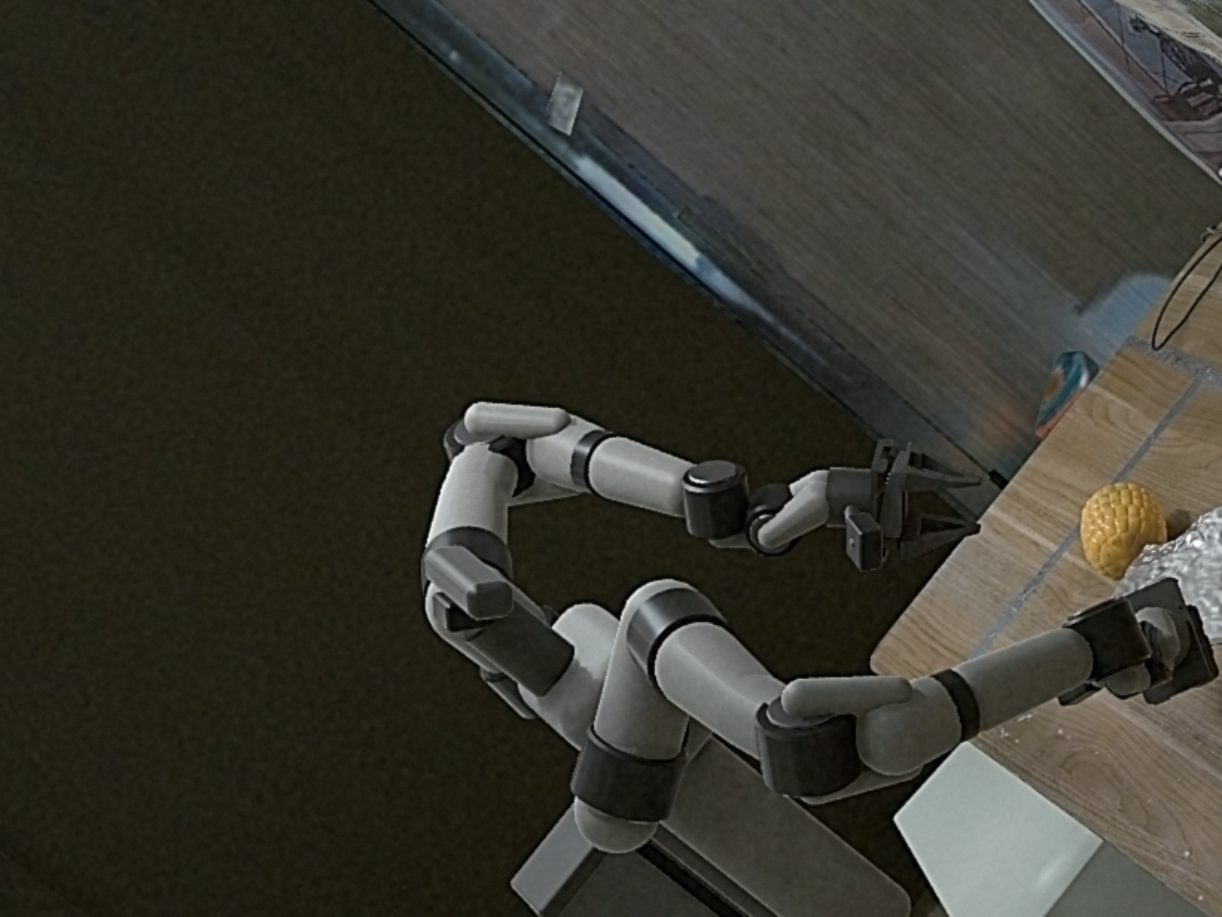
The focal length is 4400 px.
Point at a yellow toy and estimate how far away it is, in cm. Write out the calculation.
Location: (1131, 524)
Edges: (1086, 555), (1154, 497)
Apparent size = sqrt((1154 - 1086)**2 + (555 - 497)**2) = 89 px
Actual size ~ 9.7 cm
Depth = focal length * actual size / apparent size = 4400 * 9.7 / 89 = 479.6 cm
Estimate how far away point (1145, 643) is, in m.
3.81
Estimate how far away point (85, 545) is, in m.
5.84
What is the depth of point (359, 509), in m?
5.93
